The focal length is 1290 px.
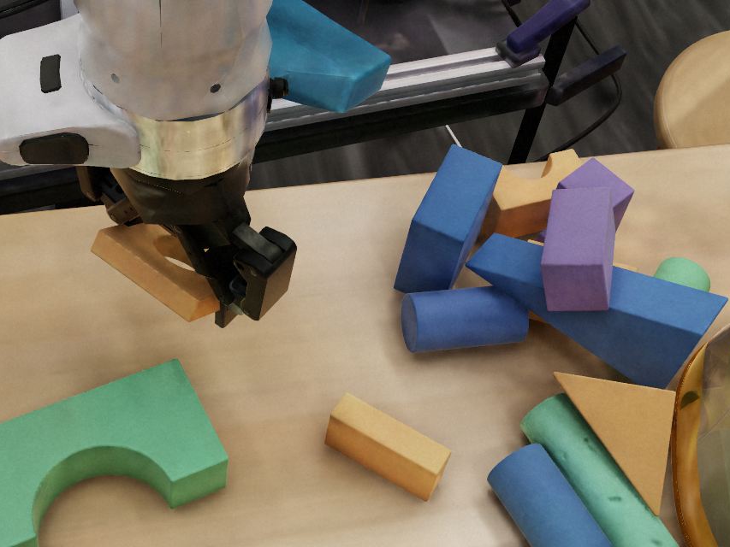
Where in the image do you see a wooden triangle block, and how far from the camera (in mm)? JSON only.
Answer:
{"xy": [614, 411], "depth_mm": 769}

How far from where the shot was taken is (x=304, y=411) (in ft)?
2.654

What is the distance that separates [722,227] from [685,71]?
0.595m

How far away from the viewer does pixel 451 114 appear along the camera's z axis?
3.422 feet

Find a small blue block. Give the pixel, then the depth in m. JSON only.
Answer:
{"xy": [472, 309], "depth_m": 0.824}

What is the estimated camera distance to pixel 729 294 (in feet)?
2.982

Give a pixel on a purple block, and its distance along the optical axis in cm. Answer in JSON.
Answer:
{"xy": [586, 249], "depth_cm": 76.9}

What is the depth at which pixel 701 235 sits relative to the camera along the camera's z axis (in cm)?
93.7

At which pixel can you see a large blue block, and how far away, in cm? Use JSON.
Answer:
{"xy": [440, 234], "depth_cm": 81.0}

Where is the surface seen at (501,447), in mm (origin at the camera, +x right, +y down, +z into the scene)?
(86, 110, 813)

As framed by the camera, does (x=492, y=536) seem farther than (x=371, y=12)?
No

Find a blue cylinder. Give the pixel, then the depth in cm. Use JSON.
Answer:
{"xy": [551, 497], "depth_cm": 75.2}

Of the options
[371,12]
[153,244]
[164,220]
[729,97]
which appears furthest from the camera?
[729,97]

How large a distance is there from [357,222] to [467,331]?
128mm

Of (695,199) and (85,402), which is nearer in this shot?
(85,402)

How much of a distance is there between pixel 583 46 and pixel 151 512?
197.2 cm

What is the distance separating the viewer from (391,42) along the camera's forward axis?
42.00 inches

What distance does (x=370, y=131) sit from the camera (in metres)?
1.021

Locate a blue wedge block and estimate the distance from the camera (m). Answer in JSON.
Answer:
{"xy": [632, 329], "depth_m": 0.780}

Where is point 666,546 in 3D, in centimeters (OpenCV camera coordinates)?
(17.4, 15.8, 74.6)

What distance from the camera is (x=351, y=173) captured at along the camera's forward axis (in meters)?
2.294

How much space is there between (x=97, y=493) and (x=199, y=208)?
21.3 cm

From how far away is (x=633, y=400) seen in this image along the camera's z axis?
30.21 inches
